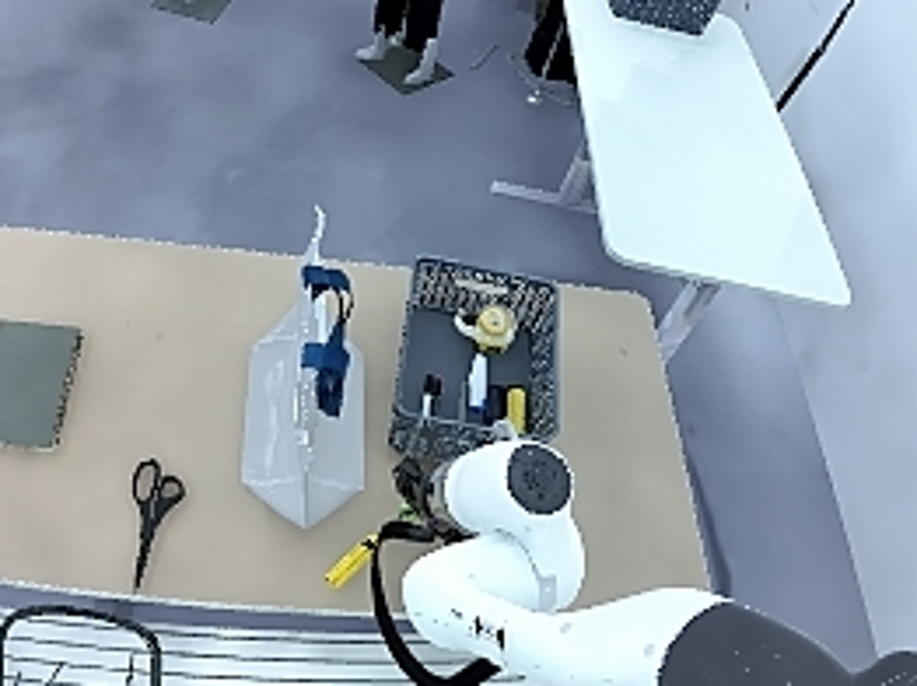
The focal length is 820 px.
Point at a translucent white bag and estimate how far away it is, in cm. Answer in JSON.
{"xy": [323, 404], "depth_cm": 102.3}
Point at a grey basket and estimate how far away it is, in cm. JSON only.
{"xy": [421, 341], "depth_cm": 128.9}
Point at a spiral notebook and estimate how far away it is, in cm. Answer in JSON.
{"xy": [22, 376], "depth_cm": 100.6}
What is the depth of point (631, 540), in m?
1.20
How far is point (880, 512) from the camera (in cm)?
232.8
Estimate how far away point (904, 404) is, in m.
2.28
